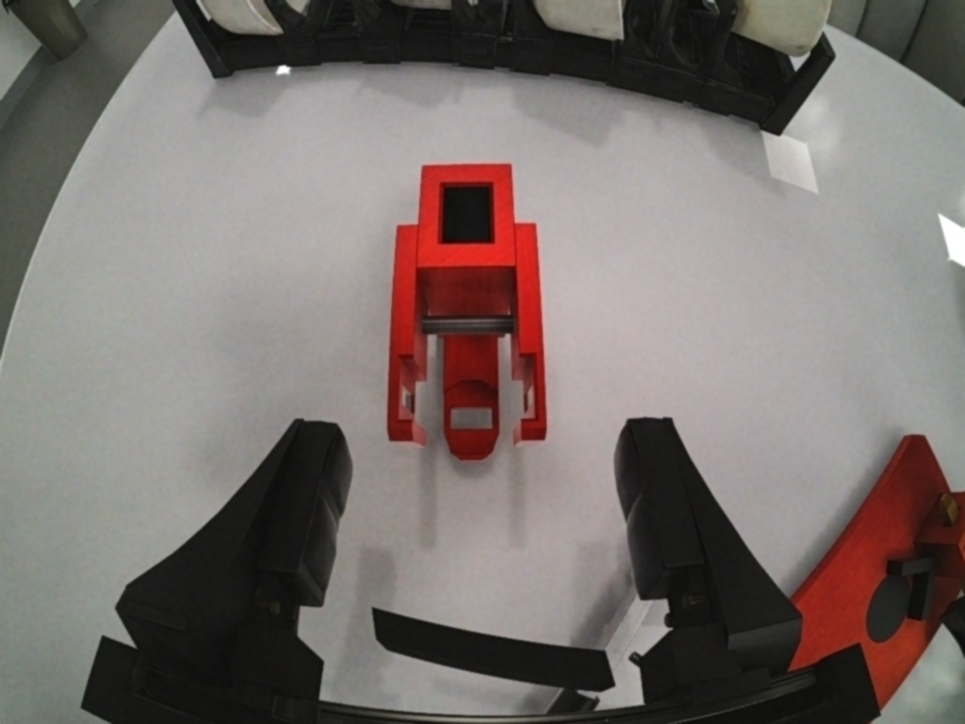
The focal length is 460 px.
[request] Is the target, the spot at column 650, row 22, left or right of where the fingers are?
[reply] right
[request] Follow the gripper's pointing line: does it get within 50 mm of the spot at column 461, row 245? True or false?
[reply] true
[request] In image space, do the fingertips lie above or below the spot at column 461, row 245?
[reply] below
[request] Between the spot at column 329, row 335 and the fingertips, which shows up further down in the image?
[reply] the fingertips
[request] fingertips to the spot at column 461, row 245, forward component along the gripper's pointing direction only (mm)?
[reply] 43 mm
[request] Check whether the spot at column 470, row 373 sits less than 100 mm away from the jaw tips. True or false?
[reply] true
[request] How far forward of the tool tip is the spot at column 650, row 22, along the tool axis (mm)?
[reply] 212 mm
